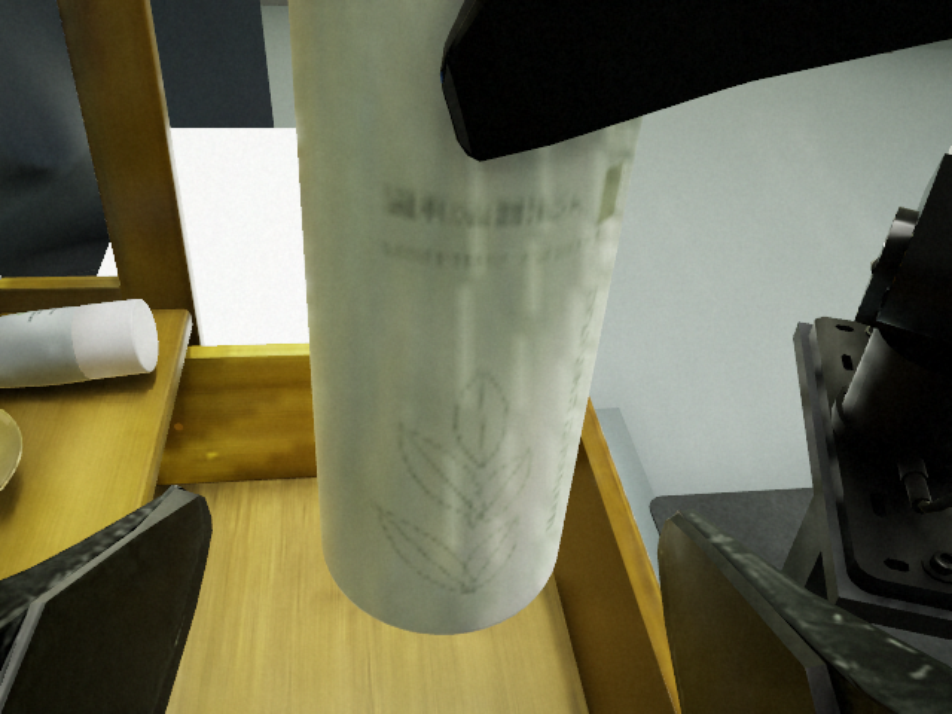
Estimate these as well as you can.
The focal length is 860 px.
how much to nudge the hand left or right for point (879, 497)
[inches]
right: 7.5 in
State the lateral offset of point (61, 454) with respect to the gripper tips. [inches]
left: 7.4 in
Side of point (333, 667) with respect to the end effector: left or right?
left
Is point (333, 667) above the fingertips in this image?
no
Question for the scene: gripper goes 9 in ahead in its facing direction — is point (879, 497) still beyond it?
no
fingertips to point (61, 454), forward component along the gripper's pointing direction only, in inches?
6.2 in
